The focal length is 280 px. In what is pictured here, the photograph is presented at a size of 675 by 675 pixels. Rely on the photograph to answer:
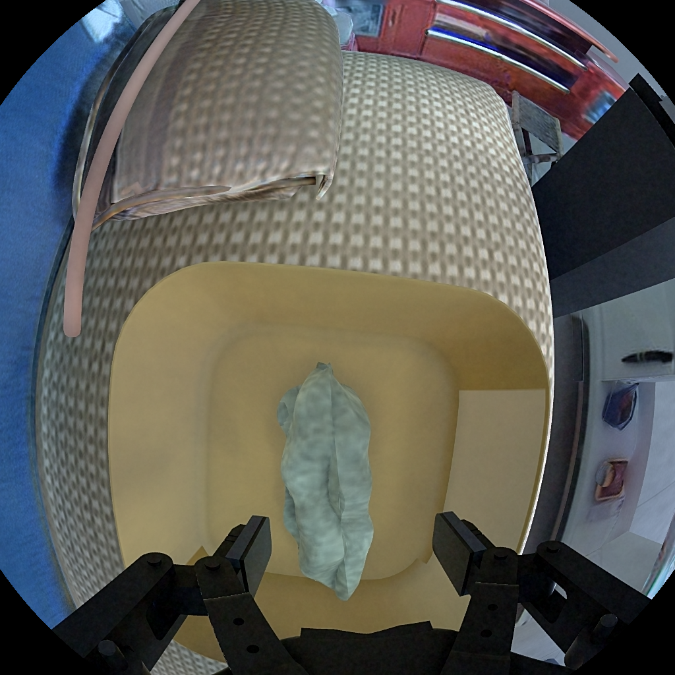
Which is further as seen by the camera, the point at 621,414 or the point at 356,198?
the point at 621,414

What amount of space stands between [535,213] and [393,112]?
0.563 ft

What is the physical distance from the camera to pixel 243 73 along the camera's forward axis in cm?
11.1

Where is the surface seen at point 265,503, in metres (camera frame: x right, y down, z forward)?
(-0.047, 0.108, 0.157)

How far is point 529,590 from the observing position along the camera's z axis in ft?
0.159

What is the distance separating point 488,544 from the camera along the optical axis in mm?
74

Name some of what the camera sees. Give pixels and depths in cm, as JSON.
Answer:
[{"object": "dark blue packet", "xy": [613, 418], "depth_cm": 45.0}, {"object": "pale green cloth", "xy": [320, 443], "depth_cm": 13.1}, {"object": "long pink stick", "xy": [89, 197], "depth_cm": 9.2}]

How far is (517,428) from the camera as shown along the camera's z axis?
108 millimetres

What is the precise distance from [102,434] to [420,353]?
0.828ft

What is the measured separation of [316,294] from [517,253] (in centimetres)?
18.6

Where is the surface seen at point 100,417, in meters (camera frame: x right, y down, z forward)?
(-0.191, 0.065, 0.165)

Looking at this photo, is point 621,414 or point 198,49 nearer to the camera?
point 198,49

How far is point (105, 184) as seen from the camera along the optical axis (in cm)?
11.9

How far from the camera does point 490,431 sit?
0.128 meters

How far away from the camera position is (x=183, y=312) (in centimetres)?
11.8

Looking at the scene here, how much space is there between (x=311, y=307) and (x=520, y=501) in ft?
0.444

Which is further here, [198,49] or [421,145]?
[421,145]

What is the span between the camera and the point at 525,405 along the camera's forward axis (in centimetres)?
10.6
